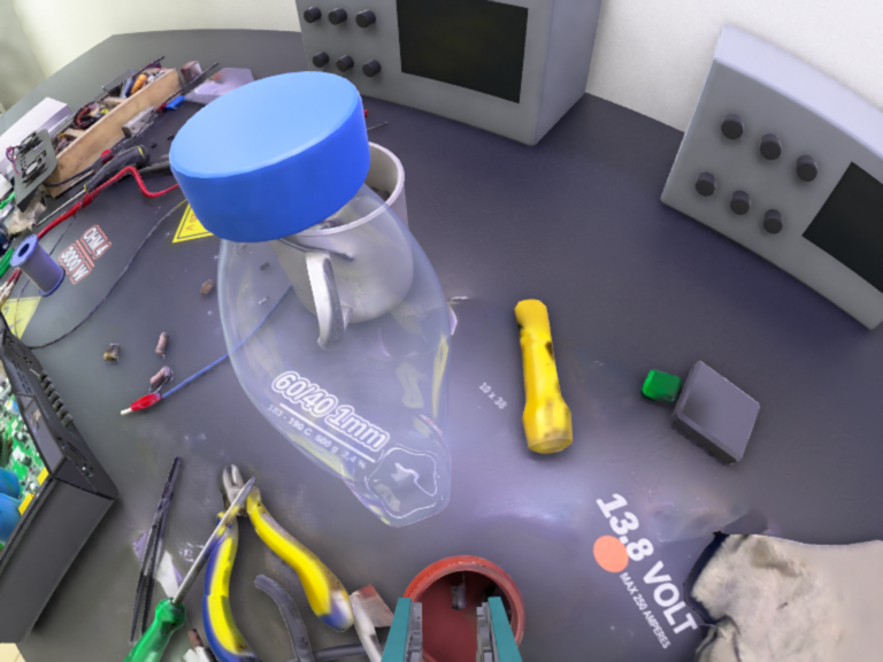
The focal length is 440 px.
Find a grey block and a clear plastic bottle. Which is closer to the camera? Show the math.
Grey block: at (715, 412), depth ≈ 23.2 cm
Clear plastic bottle: at (337, 336), depth ≈ 6.7 cm
Depths: 6.7 < 23.2
Answer: clear plastic bottle
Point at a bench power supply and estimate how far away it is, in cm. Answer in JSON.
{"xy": [813, 186], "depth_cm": 24.0}
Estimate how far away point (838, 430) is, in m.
0.230
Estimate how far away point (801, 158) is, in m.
0.229
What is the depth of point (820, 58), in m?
0.253
